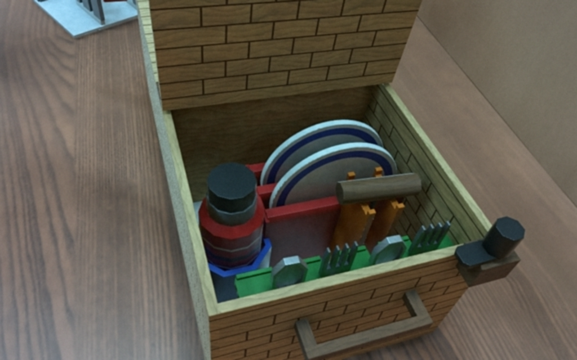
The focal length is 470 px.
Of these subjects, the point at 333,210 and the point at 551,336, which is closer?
the point at 333,210

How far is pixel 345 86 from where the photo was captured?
37.8 centimetres

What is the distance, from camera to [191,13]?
0.942ft

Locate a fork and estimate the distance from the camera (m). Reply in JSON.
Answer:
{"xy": [344, 267], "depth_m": 0.307}

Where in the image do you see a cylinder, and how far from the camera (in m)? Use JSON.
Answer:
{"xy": [231, 193], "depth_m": 0.305}

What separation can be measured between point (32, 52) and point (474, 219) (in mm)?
561

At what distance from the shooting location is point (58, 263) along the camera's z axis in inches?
15.92

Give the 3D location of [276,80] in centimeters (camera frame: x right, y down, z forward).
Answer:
(-0.9, -7.5, 35.0)

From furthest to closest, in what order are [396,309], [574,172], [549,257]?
[574,172], [549,257], [396,309]

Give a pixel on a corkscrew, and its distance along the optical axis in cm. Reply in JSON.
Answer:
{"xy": [388, 184], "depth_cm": 33.3}

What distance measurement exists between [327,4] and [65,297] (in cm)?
30.7

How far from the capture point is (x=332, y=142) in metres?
0.375

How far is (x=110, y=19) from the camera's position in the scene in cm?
65.0

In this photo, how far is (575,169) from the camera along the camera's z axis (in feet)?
1.671

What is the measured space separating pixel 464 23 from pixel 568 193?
0.914 ft

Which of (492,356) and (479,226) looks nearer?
(479,226)

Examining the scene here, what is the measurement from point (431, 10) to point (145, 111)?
18.26 inches

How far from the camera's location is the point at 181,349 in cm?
36.6

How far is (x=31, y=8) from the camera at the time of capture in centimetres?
66.0

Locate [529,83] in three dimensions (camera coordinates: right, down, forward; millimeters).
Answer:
(286, -115, 558)
